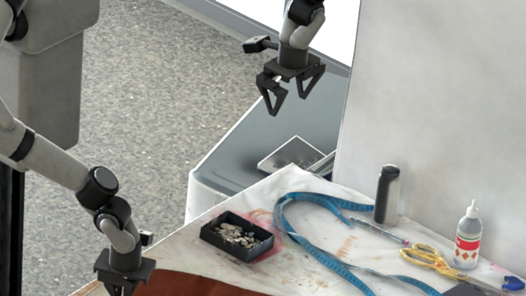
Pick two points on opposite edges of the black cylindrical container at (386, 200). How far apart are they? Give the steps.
Actual span ≈ 12.3 cm
Edges: (383, 225), (391, 164)
Apparent span = √((391 - 383)² + (225 - 164)²) = 62 px
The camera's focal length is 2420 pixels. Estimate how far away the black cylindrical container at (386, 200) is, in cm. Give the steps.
Depth = focal length × actual span / apparent span = 2420 × 12.3 / 62 = 480.1 cm
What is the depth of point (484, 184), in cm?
462.9
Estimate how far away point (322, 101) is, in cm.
529.3
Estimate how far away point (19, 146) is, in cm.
422.5
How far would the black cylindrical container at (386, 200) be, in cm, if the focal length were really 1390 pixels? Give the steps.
Depth = focal length × actual span / apparent span = 1390 × 12.3 / 62 = 275.8 cm
